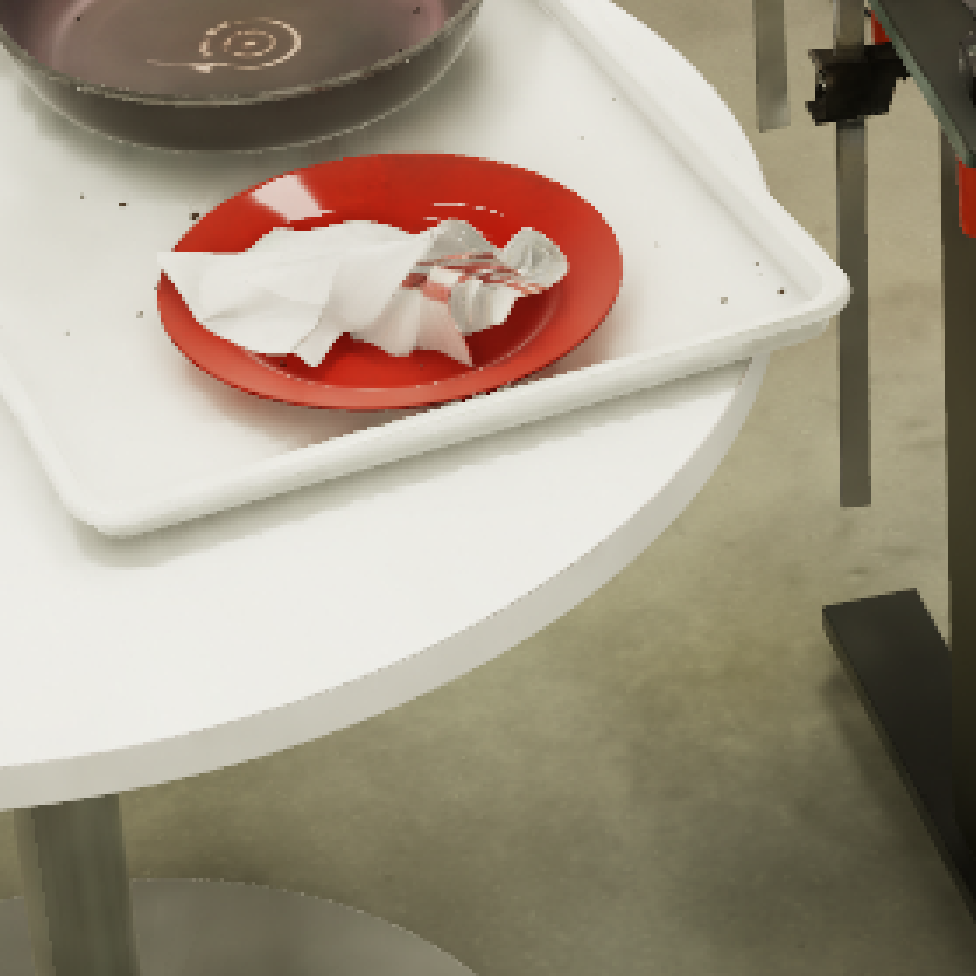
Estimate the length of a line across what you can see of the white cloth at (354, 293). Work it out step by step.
True span ≈ 20.3 cm
Edges: (179, 293), (537, 293)
Span in the image = 537 - 179 = 358 px
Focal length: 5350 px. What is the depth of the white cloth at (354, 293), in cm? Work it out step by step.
Depth = focal length × true span / span in the image = 5350 × 20.3 / 358 = 303.4 cm
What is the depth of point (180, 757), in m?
2.677
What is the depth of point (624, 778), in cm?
374.7
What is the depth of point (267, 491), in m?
2.827
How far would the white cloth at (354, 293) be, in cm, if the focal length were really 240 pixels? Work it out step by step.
Depth = focal length × true span / span in the image = 240 × 20.3 / 358 = 13.6 cm
